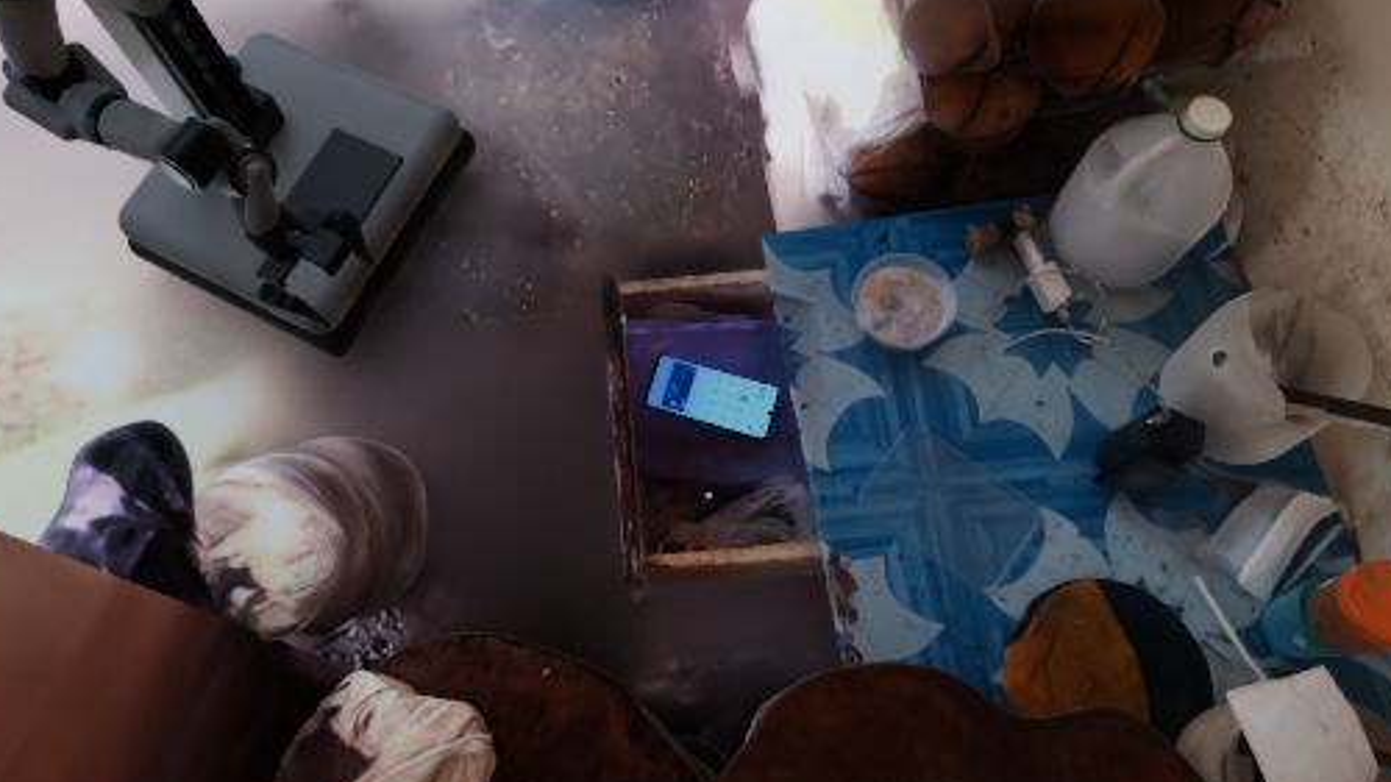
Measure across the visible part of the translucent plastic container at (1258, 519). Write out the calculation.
Real size ~ 11.8 cm
Edges: (1233, 578), (1300, 490)
Size in the image = sqrt((1300 - 1233)**2 + (578 - 490)**2) = 111 px
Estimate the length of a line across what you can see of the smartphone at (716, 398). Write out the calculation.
Real size ~ 15.5 cm
Edges: (651, 380), (773, 415)
Size in the image = sqrt((773 - 651)**2 + (415 - 380)**2) = 127 px
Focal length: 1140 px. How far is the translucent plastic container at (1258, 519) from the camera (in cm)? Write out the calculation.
Depth = focal length * real size / size in the image = 1140 * 11.8 / 111 = 121.2 cm
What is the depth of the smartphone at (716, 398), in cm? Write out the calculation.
Depth = focal length * real size / size in the image = 1140 * 15.5 / 127 = 139.1 cm
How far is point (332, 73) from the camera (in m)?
2.094
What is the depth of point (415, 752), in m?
1.163
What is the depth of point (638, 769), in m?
1.176
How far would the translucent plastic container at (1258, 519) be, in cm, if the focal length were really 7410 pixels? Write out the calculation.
Depth = focal length * real size / size in the image = 7410 * 11.8 / 111 = 787.7 cm
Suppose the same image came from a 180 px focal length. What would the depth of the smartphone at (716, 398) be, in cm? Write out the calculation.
Depth = focal length * real size / size in the image = 180 * 15.5 / 127 = 22.0 cm
